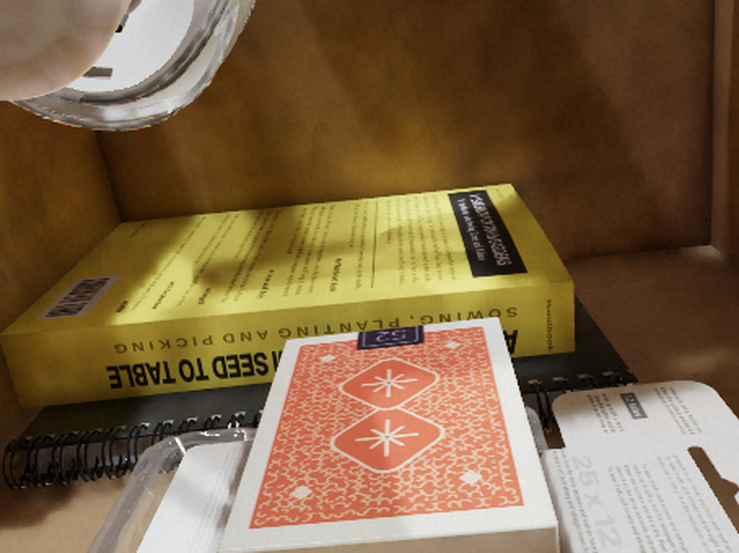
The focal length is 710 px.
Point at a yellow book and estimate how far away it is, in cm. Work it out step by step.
Pixel: (197, 301)
Edge pixels: (14, 321), (562, 265)
Apparent span = √((562 - 14)² + (321 - 265)²) = 551 px
Physical span ≈ 20.6 cm
Depth = focal length × physical span / apparent span = 710 × 20.6 / 551 = 26.5 cm
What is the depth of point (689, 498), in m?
0.164
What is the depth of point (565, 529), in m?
0.161
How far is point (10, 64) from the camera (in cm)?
9.3
